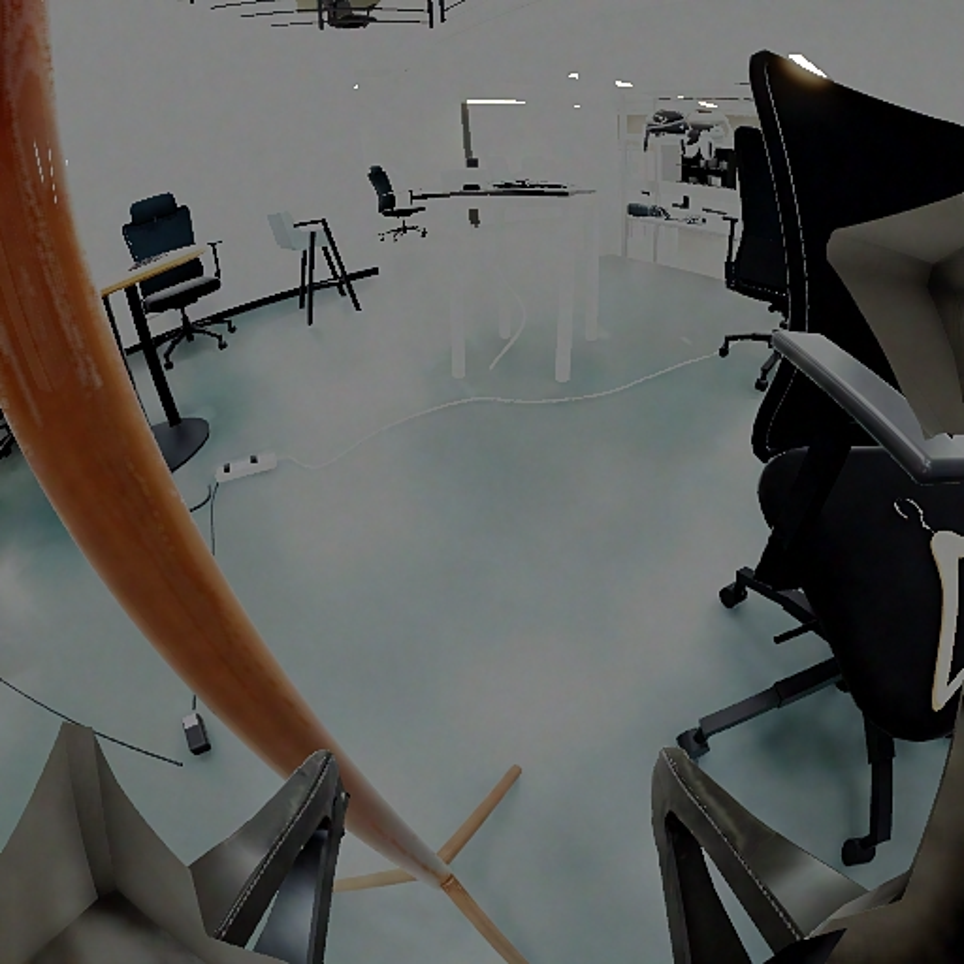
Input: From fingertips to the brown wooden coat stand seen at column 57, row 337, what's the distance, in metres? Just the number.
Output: 0.136
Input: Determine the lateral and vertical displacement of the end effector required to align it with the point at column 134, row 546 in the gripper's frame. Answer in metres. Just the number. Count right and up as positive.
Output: (-0.094, 0.039)
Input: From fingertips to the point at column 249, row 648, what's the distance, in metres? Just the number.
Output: 0.101
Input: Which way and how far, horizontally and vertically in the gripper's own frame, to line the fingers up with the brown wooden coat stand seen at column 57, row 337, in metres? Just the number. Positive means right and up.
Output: (-0.095, 0.095)
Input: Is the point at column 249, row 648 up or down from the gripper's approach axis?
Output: down
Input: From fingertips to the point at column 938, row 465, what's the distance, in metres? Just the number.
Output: 0.348
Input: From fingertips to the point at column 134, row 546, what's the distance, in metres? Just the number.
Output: 0.106
